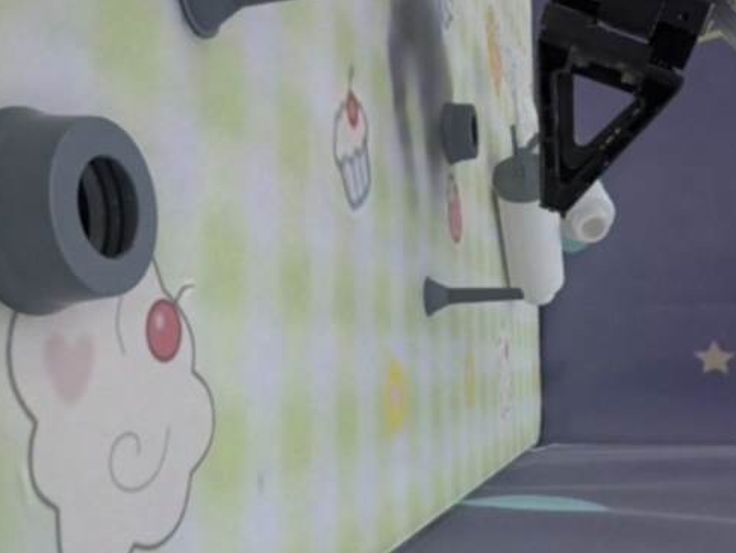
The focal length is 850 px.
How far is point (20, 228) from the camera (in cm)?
13.2
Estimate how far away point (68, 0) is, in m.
0.160
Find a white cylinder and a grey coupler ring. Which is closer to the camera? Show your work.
White cylinder: at (517, 181), depth: about 62.6 cm
Grey coupler ring: at (15, 199), depth: about 13.1 cm
Compare the depths: 13.1 < 62.6
Closer: grey coupler ring
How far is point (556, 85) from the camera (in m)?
0.369
